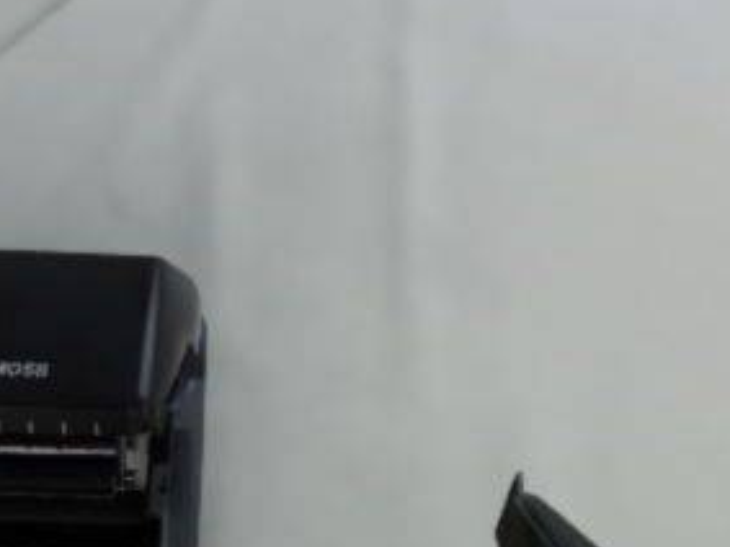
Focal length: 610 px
Given the spot at pixel (290, 138) and the spot at pixel (246, 457), the farther one from the lens is the spot at pixel (290, 138).
The depth of the spot at pixel (638, 99) is 0.35 meters.
The photo places the spot at pixel (107, 354) at a depth of 0.13 meters.
